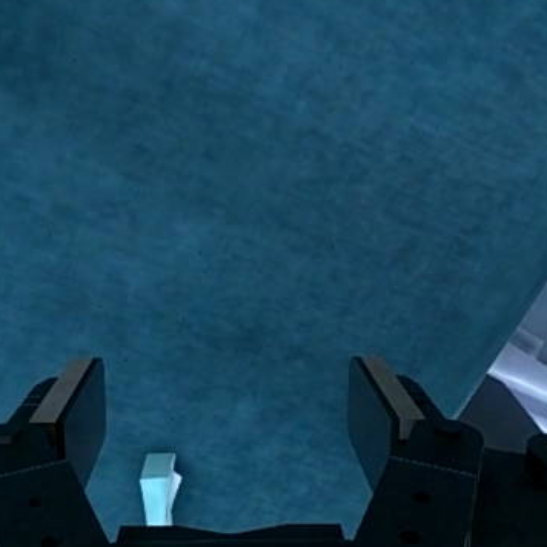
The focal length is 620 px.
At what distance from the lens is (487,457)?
11.5 cm

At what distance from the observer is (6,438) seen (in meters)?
0.10

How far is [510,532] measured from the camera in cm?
10.8

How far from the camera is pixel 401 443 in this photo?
4.68 inches

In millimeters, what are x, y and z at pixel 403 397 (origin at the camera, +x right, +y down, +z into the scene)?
(26, 25, 129)

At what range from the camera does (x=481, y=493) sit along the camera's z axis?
10.7 centimetres

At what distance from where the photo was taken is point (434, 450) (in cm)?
10.6

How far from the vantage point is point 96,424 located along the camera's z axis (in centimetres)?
14.2

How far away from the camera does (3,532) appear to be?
7.4 cm

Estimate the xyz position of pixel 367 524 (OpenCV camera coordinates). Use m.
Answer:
(0.011, 0.031, 0.078)

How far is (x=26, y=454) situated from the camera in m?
0.10
